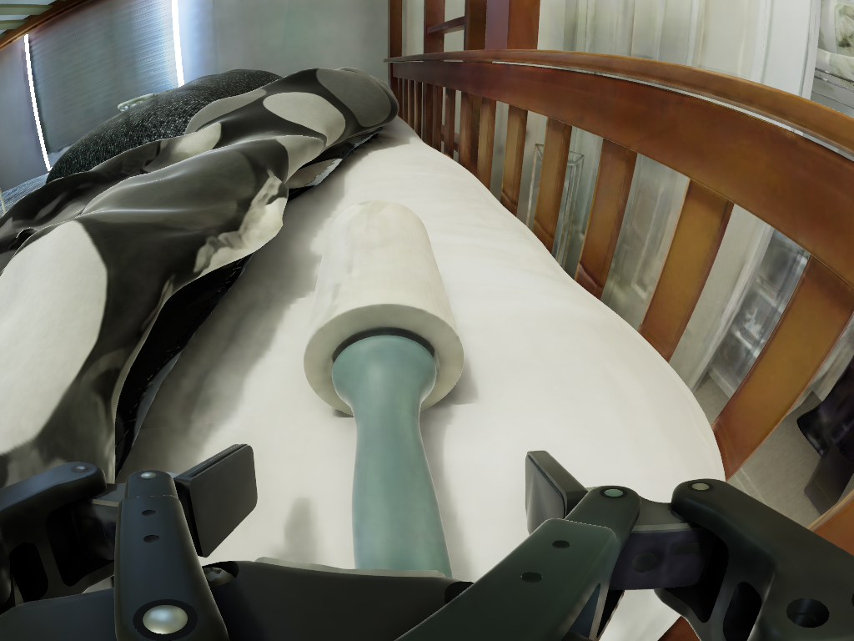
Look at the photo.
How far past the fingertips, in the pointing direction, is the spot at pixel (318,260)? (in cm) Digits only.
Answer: 13.6
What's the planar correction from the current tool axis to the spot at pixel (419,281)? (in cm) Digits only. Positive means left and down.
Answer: (-1.0, -6.6)
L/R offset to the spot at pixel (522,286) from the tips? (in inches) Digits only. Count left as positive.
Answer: -2.9
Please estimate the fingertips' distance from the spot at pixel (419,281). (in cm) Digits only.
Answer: 7.0
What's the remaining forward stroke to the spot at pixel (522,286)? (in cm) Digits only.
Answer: 11.5
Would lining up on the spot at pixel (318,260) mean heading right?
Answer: no
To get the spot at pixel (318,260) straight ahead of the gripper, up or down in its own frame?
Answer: up
